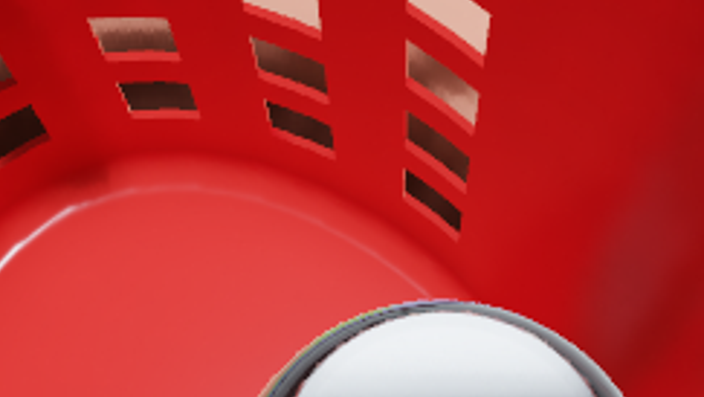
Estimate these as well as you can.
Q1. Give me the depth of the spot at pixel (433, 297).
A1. 23.5 cm.

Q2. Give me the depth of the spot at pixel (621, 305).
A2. 18.1 cm.

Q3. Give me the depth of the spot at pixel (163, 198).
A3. 24.0 cm.

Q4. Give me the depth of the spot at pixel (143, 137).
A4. 23.4 cm.

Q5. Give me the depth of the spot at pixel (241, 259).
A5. 23.8 cm.

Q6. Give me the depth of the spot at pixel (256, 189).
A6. 24.0 cm.

